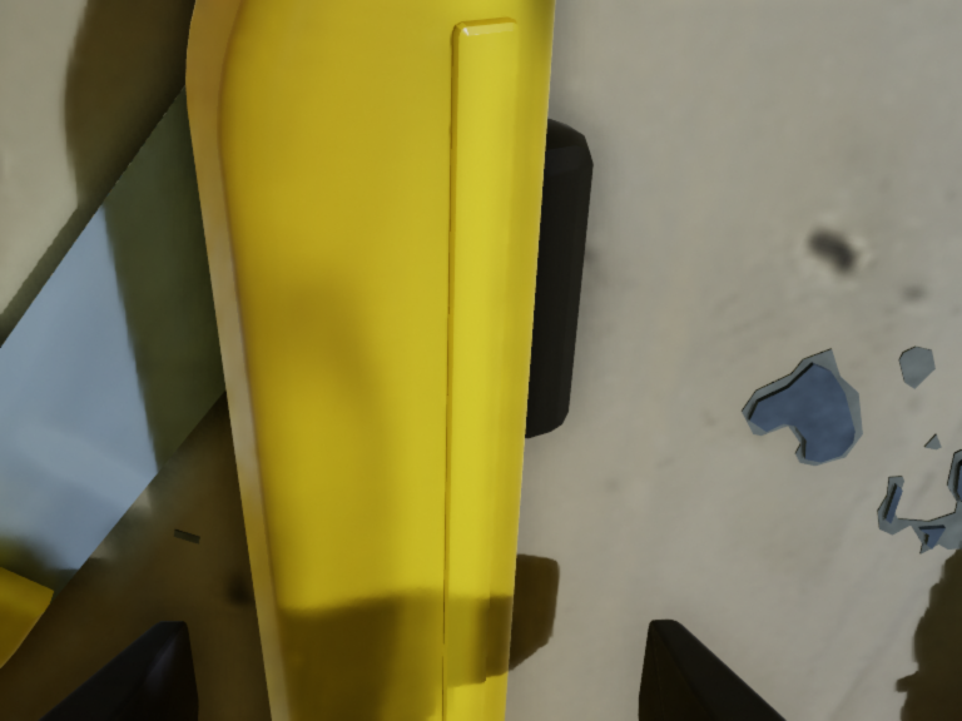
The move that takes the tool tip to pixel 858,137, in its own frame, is 1.7 in to the right, 2.2 in up and 0.5 in forward.
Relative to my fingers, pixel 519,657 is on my right.
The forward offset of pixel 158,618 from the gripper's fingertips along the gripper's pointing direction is 0.6 in.
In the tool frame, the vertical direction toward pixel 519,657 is down.
